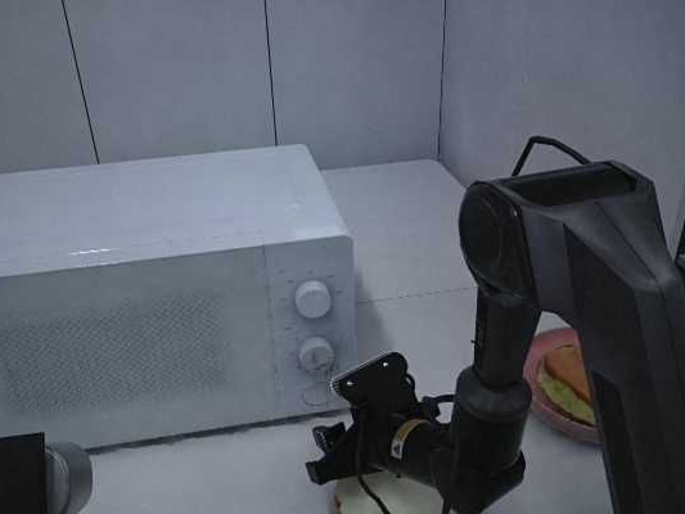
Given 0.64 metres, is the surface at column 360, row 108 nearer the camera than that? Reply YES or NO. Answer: NO.
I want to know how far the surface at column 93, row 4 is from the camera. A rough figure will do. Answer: 1.3 metres.
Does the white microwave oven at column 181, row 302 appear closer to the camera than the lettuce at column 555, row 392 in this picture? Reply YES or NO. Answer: YES.
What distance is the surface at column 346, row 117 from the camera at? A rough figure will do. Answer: 1.5 metres.
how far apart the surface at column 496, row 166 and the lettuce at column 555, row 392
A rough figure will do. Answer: 0.6 metres.
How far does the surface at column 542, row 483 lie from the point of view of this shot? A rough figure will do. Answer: 0.7 metres.
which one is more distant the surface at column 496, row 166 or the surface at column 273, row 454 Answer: The surface at column 496, row 166.
